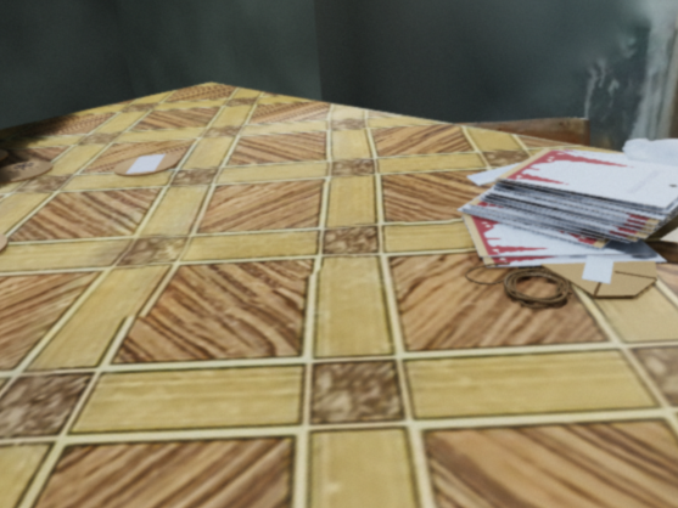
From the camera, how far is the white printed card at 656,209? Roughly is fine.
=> The white printed card at 656,209 sits about 28 centimetres away.
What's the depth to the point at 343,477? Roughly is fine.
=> I'd say 18 centimetres.
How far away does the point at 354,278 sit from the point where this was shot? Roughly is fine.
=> The camera is 30 centimetres from the point at 354,278.
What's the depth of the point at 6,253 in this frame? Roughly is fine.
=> 36 centimetres from the camera.
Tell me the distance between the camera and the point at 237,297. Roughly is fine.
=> That's 29 centimetres.
